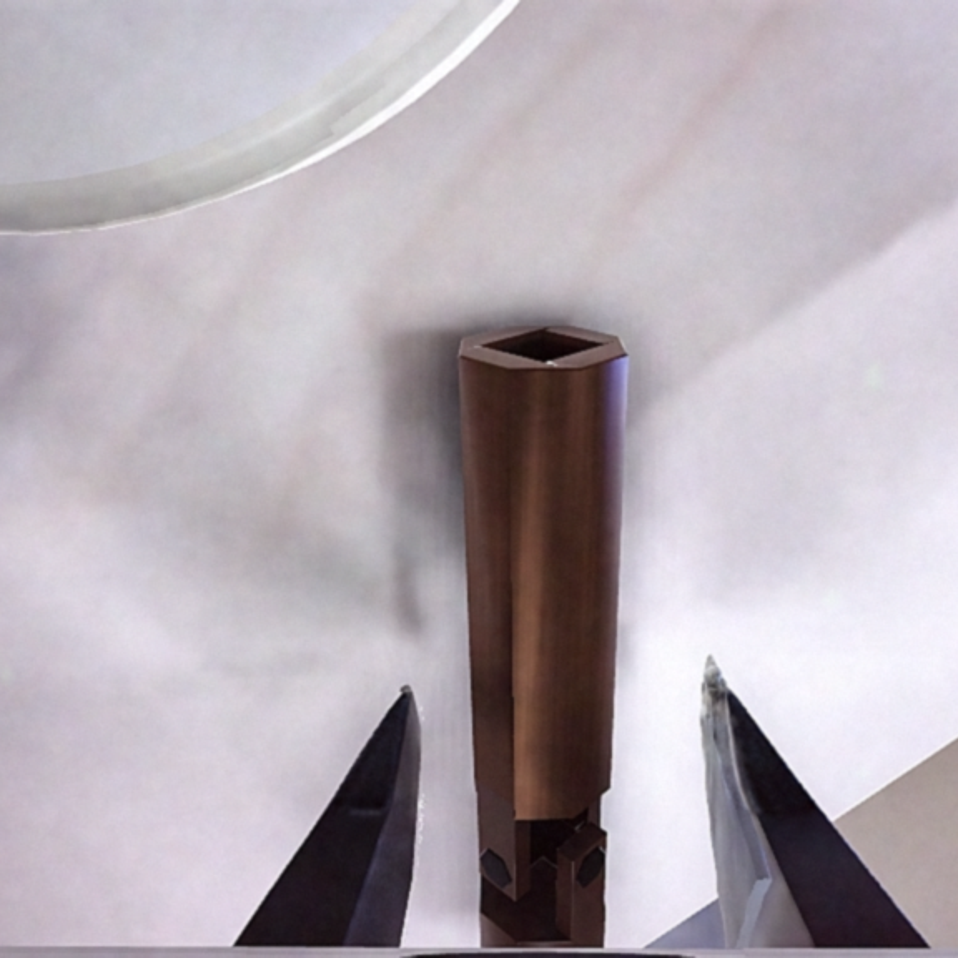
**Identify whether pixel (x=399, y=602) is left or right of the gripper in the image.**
Left.

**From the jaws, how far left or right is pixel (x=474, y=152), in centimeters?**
Estimate: 1.1 cm left.

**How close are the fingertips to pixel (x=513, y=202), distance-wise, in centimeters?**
I estimate 6.9 cm.

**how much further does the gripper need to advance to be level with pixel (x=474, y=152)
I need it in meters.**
I'd say 0.033 m.

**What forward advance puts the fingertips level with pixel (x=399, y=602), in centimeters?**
1.6 cm forward.

